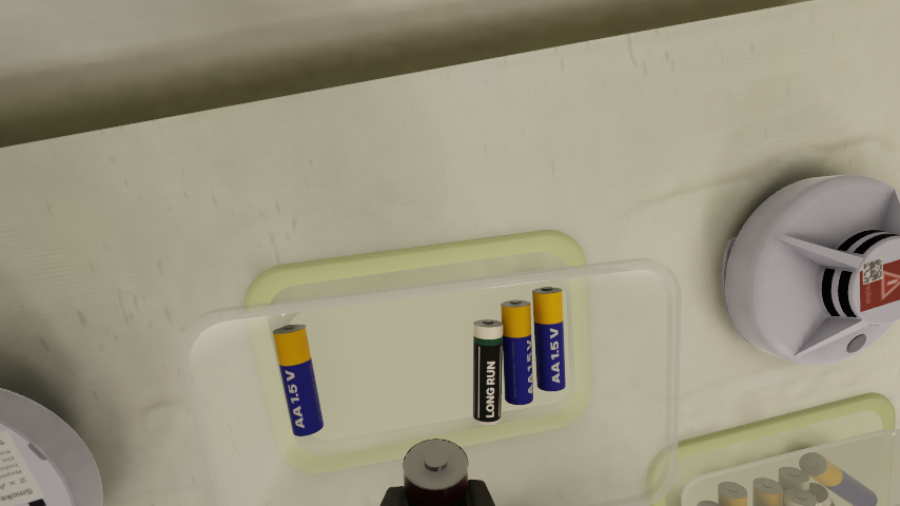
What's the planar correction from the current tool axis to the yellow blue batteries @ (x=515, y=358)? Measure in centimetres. right 3.8; down 2.7
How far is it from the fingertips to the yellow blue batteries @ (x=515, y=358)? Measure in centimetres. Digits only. 10.3
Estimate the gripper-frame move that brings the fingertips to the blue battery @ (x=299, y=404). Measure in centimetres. left 6.0; down 3.9; forward 7.8
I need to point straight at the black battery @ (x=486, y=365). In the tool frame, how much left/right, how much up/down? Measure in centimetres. right 2.4; down 2.9
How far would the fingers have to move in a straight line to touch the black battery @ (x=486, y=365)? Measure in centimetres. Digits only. 9.8
